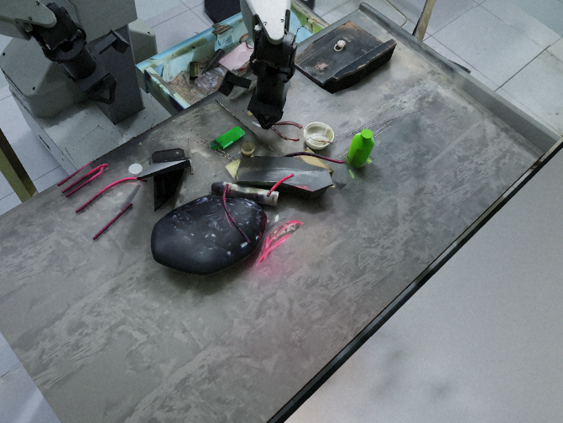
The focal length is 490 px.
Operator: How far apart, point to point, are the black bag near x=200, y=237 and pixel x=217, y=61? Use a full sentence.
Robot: The 3D distance between the black bag near x=200, y=237 and pixel x=217, y=61 comes to 59.1 centimetres.
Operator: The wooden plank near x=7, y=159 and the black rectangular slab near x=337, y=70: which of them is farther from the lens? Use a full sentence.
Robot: Out of the wooden plank near x=7, y=159 and the black rectangular slab near x=337, y=70, the one further from the camera is the black rectangular slab.
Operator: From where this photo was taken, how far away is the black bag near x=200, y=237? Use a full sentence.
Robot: The estimated depth of the black bag near x=200, y=237 from the camera is 90.1 centimetres.
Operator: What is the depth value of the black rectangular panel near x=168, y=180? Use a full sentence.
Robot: The range from the camera to the black rectangular panel near x=168, y=180 is 99.6 centimetres.
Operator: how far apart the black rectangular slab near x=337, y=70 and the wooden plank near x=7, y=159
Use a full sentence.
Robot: The distance from the black rectangular slab near x=337, y=70 to the wooden plank near x=7, y=159 is 75.0 centimetres.
